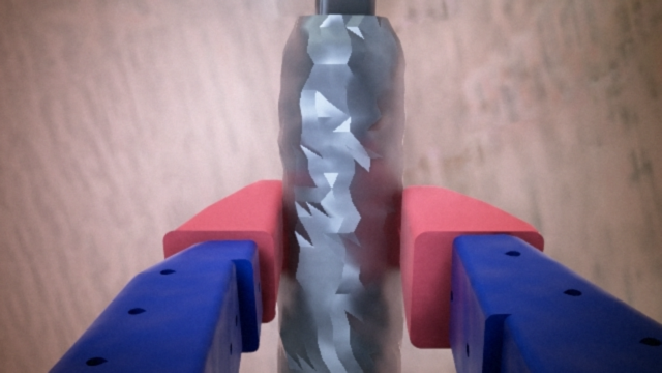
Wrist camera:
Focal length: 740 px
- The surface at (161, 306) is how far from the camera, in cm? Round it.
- Roughly 7 centimeters.
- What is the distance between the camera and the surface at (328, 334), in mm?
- Roughly 102 millimeters.
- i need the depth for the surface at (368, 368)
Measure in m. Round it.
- Roughly 0.10 meters.
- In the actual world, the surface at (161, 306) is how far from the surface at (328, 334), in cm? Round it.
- Roughly 3 centimeters.
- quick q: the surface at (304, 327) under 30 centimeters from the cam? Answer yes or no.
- Yes.
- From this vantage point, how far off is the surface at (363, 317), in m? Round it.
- Roughly 0.10 meters.
